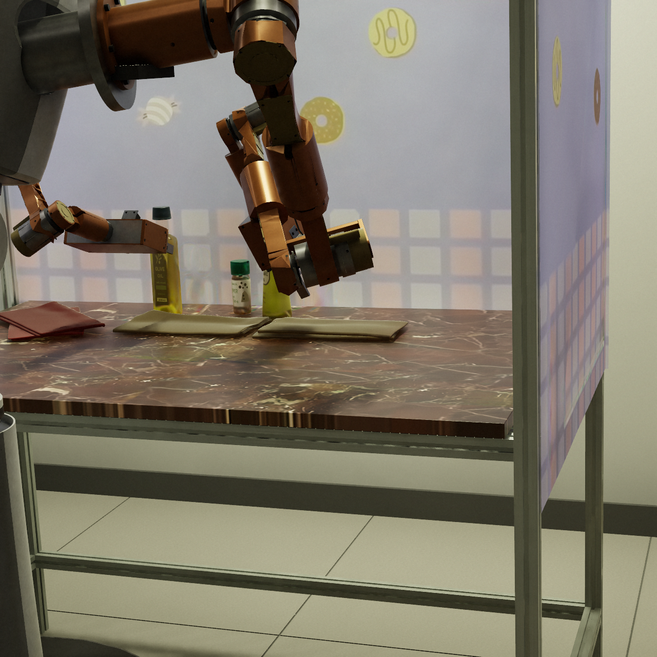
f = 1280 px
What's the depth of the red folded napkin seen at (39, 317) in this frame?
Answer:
Approx. 236 cm
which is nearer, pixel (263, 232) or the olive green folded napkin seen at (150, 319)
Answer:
Pixel (263, 232)
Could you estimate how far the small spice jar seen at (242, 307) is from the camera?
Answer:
Approx. 238 cm
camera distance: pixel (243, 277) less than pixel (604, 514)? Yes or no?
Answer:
Yes
